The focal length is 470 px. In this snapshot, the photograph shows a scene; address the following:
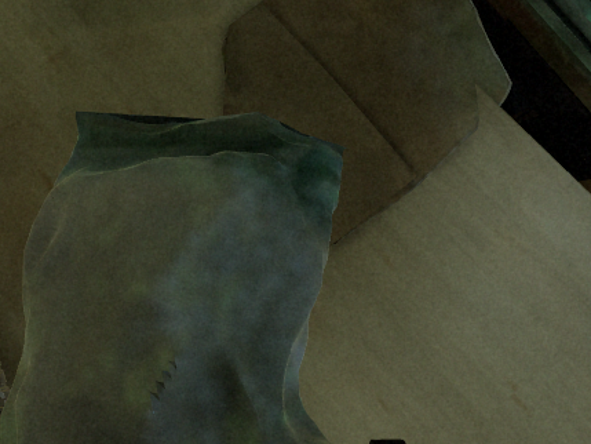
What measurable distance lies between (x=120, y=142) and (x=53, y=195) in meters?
0.028

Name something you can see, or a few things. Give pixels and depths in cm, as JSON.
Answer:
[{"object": "brown paper bag", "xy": [343, 19], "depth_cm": 33.4}]

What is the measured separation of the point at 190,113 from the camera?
0.319 m

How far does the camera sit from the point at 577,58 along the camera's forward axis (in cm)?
50.9

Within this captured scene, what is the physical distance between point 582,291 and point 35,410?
36.0 cm

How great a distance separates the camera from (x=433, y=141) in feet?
1.130

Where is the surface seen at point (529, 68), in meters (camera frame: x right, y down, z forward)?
(0.252, -0.174, 0.559)

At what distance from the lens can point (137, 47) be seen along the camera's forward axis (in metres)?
0.315

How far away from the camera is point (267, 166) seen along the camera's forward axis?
0.366 feet

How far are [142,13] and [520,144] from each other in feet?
0.938

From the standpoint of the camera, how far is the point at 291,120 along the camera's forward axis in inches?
12.89

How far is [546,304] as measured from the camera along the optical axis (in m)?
0.355

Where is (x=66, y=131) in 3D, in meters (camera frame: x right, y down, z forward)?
(-0.162, -0.063, 0.303)

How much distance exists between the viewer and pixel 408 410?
1.098 feet

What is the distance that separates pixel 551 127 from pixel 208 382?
0.613 metres
